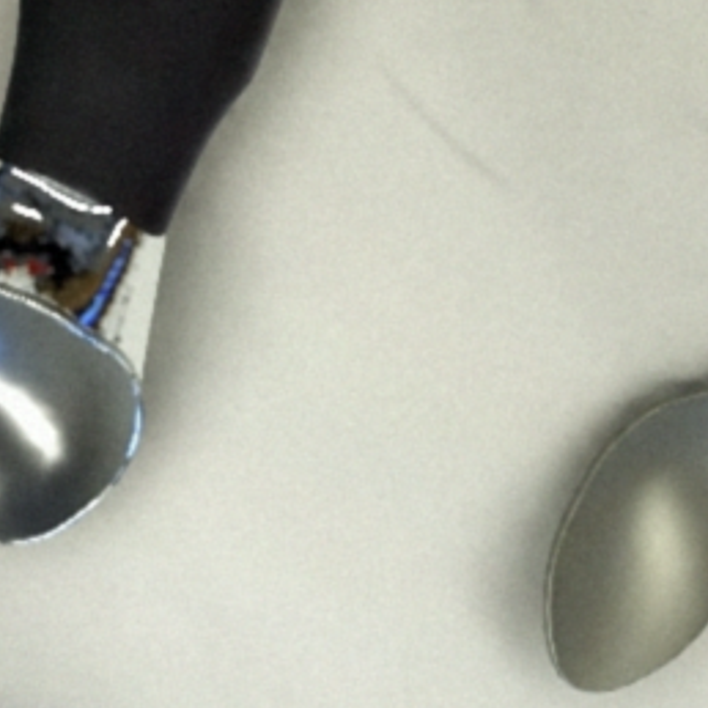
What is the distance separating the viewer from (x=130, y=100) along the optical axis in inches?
7.17

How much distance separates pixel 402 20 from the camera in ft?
0.66

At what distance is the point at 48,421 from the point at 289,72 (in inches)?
2.97

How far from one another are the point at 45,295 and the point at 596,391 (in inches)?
3.94

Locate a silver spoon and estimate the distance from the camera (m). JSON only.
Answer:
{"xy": [602, 599], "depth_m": 0.224}

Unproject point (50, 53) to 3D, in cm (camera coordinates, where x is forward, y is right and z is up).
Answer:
(18.2, -4.4, 4.3)

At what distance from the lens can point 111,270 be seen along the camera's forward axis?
0.617 feet

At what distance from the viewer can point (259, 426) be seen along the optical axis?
0.745 feet

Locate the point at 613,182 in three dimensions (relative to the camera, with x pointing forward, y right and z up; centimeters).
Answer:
(21.0, 4.4, 2.9)

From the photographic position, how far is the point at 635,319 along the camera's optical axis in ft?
0.72

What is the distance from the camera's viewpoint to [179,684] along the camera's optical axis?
24.7cm

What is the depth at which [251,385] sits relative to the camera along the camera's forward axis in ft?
0.74

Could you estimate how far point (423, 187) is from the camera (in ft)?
0.69
